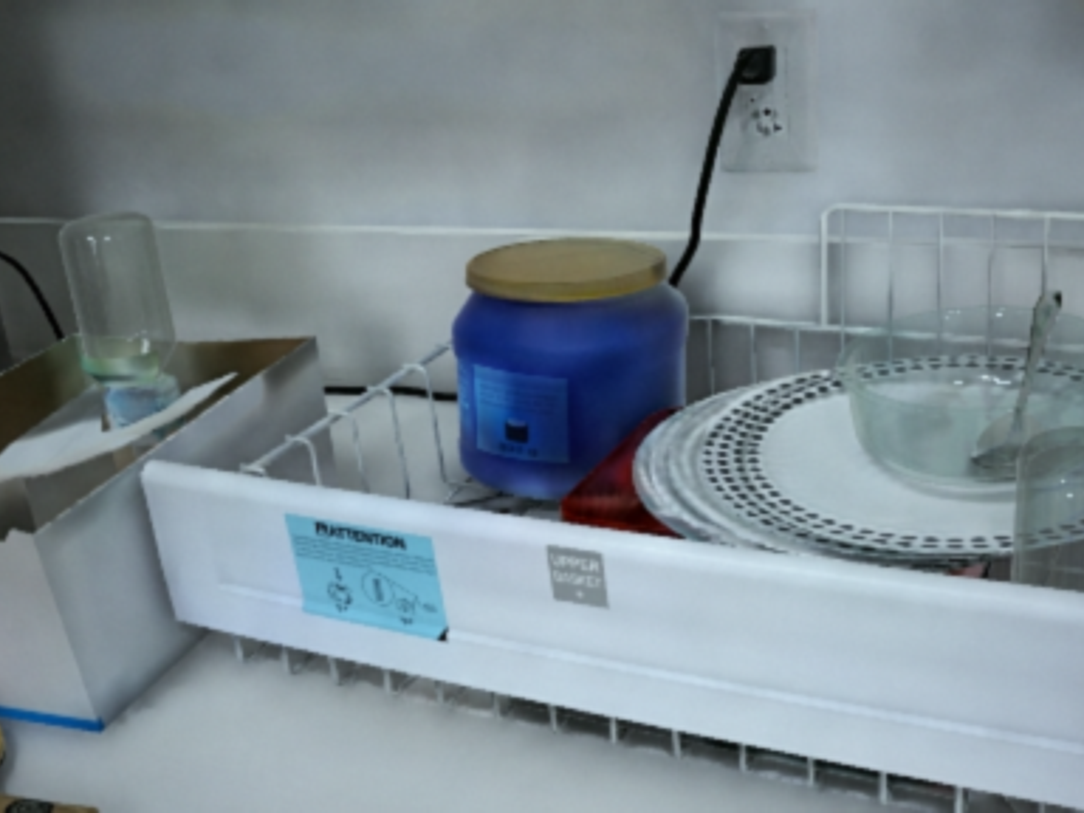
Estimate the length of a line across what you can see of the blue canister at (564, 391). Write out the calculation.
True size: about 16.2 cm
Opposite edges: (457, 398), (685, 385)
Size in the image = sqrt((685 - 457)^2 + (398 - 385)^2) = 228 px
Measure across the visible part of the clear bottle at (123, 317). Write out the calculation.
True size: about 5.7 cm
Opposite edges: (79, 326), (171, 308)
Size in the image = sqrt((171 - 79)^2 + (326 - 308)^2) = 94 px
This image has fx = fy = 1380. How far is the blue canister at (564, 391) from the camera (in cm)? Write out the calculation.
Depth = focal length * true size / size in the image = 1380 * 16.2 / 228 = 98.1 cm
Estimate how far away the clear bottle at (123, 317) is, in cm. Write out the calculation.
Depth = focal length * true size / size in the image = 1380 * 5.7 / 94 = 83.7 cm
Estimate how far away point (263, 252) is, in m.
1.220
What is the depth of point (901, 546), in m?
0.703
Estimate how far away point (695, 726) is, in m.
0.661
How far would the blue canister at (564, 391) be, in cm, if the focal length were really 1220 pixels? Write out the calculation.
Depth = focal length * true size / size in the image = 1220 * 16.2 / 228 = 86.7 cm
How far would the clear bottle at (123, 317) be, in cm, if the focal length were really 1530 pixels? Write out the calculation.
Depth = focal length * true size / size in the image = 1530 * 5.7 / 94 = 92.8 cm
